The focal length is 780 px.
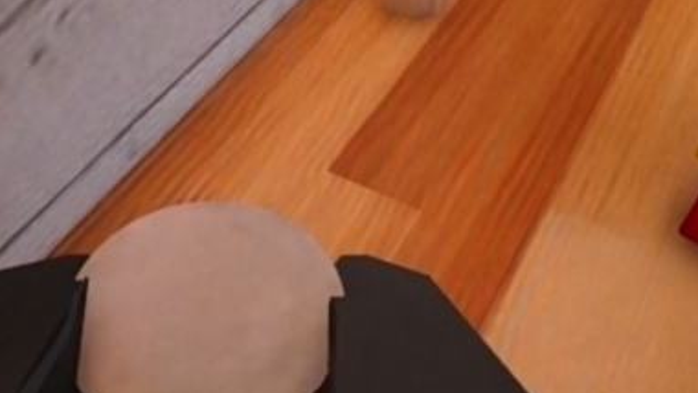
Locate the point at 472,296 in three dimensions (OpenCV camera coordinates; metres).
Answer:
(0.031, 0.026, 0.202)

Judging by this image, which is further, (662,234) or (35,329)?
(662,234)

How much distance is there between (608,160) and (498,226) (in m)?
0.044

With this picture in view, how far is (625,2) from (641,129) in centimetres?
6.6

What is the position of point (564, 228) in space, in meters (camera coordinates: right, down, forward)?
(0.059, 0.009, 0.218)

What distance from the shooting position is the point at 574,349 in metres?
0.193

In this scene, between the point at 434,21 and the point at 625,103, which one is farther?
the point at 434,21

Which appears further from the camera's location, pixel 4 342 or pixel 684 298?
pixel 684 298

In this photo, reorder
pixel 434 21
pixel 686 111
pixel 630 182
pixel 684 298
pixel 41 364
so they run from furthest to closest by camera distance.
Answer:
pixel 434 21
pixel 686 111
pixel 630 182
pixel 684 298
pixel 41 364

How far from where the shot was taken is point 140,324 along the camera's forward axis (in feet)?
0.251

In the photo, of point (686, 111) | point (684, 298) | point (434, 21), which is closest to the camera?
point (684, 298)

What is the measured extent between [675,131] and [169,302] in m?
0.206

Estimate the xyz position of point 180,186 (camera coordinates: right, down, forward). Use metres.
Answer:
(-0.048, -0.003, 0.222)

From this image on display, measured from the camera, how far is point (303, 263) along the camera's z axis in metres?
0.082

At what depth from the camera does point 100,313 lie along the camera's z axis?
0.077 meters

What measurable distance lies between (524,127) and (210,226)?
17.5cm

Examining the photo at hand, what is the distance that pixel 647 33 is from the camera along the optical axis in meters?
0.276

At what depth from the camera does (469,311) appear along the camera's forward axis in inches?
7.83

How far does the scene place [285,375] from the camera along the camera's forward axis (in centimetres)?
7.4

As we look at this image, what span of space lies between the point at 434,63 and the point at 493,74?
0.019 meters

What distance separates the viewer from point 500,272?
0.207m

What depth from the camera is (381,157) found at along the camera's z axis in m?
0.233

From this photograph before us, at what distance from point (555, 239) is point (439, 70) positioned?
7.4 cm
